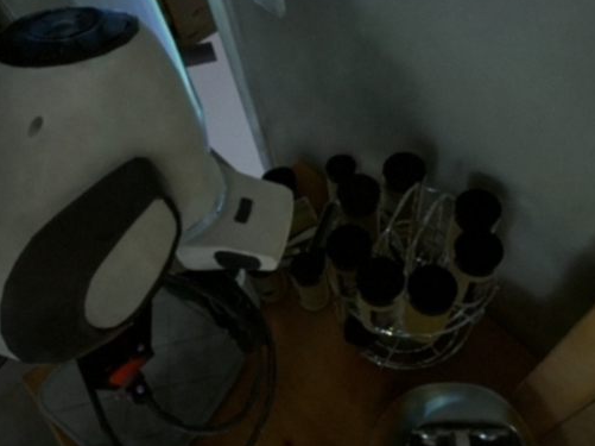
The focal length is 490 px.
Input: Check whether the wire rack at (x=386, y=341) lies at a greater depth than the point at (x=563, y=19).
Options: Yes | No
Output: Yes
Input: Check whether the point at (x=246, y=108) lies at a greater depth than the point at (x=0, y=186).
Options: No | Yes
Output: Yes
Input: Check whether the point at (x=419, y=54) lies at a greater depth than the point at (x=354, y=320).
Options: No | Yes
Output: No
